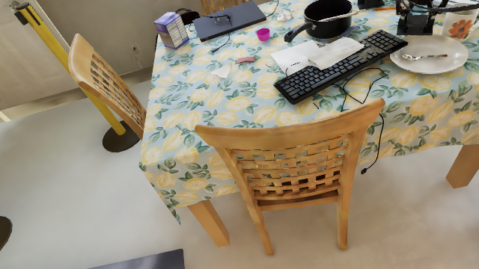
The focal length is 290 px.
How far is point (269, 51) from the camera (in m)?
1.189
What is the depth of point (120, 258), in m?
1.549
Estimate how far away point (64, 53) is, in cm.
167.8
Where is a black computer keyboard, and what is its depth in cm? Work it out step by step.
Location: (329, 76)
Endpoints: (282, 94), (395, 35)
Size in pixels = √((395 − 282)² + (94 − 35)²) = 127 px
True size ≈ 44.8 cm
Depth = focal length × true size / size in pixels = 290 × 44.8 / 127 = 102.3 cm
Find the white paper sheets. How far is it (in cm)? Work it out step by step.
Location: (337, 49)
Endpoints: (306, 64), (358, 42)
Size in pixels = √((358 − 306)² + (64 − 42)²) = 56 px
True size ≈ 19.3 cm
Depth = focal length × true size / size in pixels = 290 × 19.3 / 56 = 99.9 cm
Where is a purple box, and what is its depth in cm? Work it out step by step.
Location: (172, 28)
Endpoints: (160, 36), (184, 25)
Size in pixels = √((184 − 160)² + (36 − 25)²) = 26 px
True size ≈ 12.4 cm
Depth = focal length × true size / size in pixels = 290 × 12.4 / 26 = 138.3 cm
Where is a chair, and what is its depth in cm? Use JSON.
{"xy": [337, 125], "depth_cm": 63.1}
